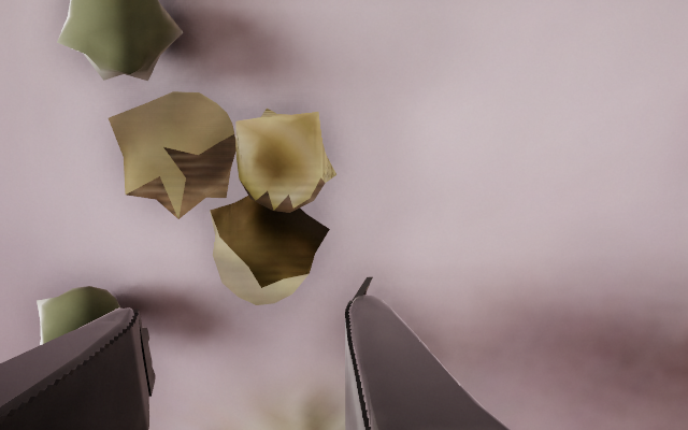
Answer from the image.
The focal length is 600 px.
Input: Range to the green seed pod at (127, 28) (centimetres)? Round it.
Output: 7
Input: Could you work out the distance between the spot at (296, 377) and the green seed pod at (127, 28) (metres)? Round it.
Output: 0.06
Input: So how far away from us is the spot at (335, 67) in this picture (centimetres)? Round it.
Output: 8
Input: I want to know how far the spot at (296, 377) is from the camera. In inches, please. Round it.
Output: 4
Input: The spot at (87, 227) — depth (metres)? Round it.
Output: 0.09
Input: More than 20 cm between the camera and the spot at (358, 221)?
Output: no
